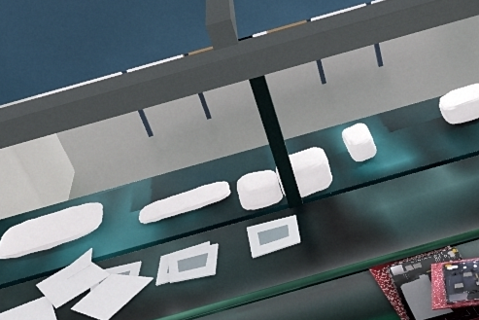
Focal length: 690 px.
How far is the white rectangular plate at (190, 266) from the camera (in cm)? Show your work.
Physical span ≈ 12.8 cm
Edges: (169, 268), (216, 259)
Span in the image = √((216 − 169)² + (268 − 259)²) = 48 px
Depth = focal length × physical span ÷ span in the image = 690 × 12.8 ÷ 48 = 184.0 cm
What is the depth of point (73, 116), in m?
0.778
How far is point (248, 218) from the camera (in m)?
1.928
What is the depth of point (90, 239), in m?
2.012
